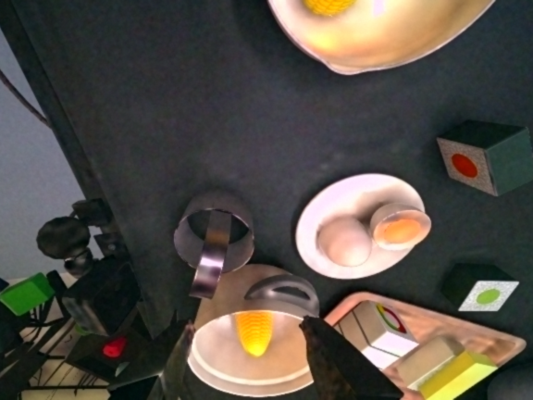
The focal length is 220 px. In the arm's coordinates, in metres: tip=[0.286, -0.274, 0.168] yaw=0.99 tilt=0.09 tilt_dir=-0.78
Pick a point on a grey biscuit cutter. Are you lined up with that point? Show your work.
Grey biscuit cutter: pixel (203, 257)
Where the gripper would land: (245, 210)
Error right in the picture ≈ -0.024 m
Error up in the picture ≈ 0.007 m, ignoring height (the point only appears below the landing spot because of the viewpoint)
Picture right, in the arm's axes = (cos(yaw), sin(yaw)) = (cos(0.99), sin(0.99)) = (0.549, 0.836)
Picture up, in the arm's axes = (-sin(yaw), cos(yaw)) = (-0.836, 0.549)
Move = error right * picture right + error up * picture up = -0.024 * (0.549, 0.836) + 0.007 * (-0.836, 0.549) = (-0.019, -0.016) m
Goal = tip + move = (0.286, -0.274) + (-0.019, -0.016) = (0.267, -0.290) m
Distance to move = sqrt((-0.019)^2 + (-0.016)^2) = 0.025 m
Lined up (within 0.02 m)? 0.025 >= 0.02, so no
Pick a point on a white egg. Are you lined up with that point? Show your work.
White egg: pixel (352, 235)
Where the gripper would land: (245, 210)
Error right in the picture ≈ 0.078 m
Error up in the picture ≈ -0.008 m
Picture right, in the arm's axes = (cos(yaw), sin(yaw)) = (cos(0.99), sin(0.99)) = (0.549, 0.836)
Picture up, in the arm's axes = (-sin(yaw), cos(yaw)) = (-0.836, 0.549)
Move = error right * picture right + error up * picture up = 0.078 * (0.549, 0.836) + (-0.008) * (-0.836, 0.549) = (0.050, 0.061) m
Goal = tip + move = (0.286, -0.274) + (0.050, 0.061) = (0.336, -0.213) m
Distance to move = sqrt(0.050^2 + 0.061^2) = 0.079 m
Lined up (within 0.02 m)? 0.079 >= 0.02, so no
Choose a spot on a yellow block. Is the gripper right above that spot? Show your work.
Yellow block: pixel (475, 369)
Where the gripper would land: (245, 210)
Error right in the picture ≈ 0.222 m
Error up in the picture ≈ -0.154 m
Picture right, in the arm's axes = (cos(yaw), sin(yaw)) = (cos(0.99), sin(0.99)) = (0.549, 0.836)
Picture up, in the arm's axes = (-sin(yaw), cos(yaw)) = (-0.836, 0.549)
Move = error right * picture right + error up * picture up = 0.222 * (0.549, 0.836) + (-0.154) * (-0.836, 0.549) = (0.251, 0.101) m
Goal = tip + move = (0.286, -0.274) + (0.251, 0.101) = (0.537, -0.173) m
Distance to move = sqrt(0.251^2 + 0.101^2) = 0.271 m
Lined up (within 0.02 m)? 0.271 >= 0.02, so no
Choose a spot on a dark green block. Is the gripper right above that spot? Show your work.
Dark green block: pixel (482, 147)
Where the gripper would land: (245, 210)
Error right in the picture ≈ 0.134 m
Error up in the picture ≈ 0.059 m
Picture right, in the arm's axes = (cos(yaw), sin(yaw)) = (cos(0.99), sin(0.99)) = (0.549, 0.836)
Picture up, in the arm's axes = (-sin(yaw), cos(yaw)) = (-0.836, 0.549)
Move = error right * picture right + error up * picture up = 0.134 * (0.549, 0.836) + 0.059 * (-0.836, 0.549) = (0.024, 0.144) m
Goal = tip + move = (0.286, -0.274) + (0.024, 0.144) = (0.310, -0.130) m
Distance to move = sqrt(0.024^2 + 0.144^2) = 0.146 m
Lined up (within 0.02 m)? 0.146 >= 0.02, so no
